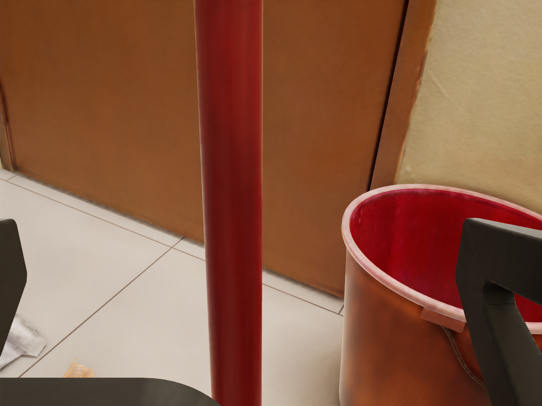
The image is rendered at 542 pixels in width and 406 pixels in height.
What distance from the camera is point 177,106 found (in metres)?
1.034

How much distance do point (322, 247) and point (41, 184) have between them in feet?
2.252

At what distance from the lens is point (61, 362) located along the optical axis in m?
0.891

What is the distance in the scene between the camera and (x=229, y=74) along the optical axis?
0.155 metres

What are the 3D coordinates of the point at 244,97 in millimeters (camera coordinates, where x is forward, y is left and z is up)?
(159, 7, 29)

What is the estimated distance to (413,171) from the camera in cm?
87.2

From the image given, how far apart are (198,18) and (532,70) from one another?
0.690 m

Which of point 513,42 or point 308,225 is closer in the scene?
point 513,42

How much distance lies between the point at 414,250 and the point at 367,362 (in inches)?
8.68

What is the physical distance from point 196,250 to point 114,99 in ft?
1.089

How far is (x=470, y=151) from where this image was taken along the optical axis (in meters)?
0.819

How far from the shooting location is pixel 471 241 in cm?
11.0

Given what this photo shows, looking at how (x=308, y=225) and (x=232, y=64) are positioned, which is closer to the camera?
(x=232, y=64)

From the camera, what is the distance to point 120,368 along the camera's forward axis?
0.890 m

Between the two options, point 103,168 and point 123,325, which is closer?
point 123,325

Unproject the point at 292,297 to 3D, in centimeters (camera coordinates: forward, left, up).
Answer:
(106.5, -4.0, -17.3)

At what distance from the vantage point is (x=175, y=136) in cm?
106.7
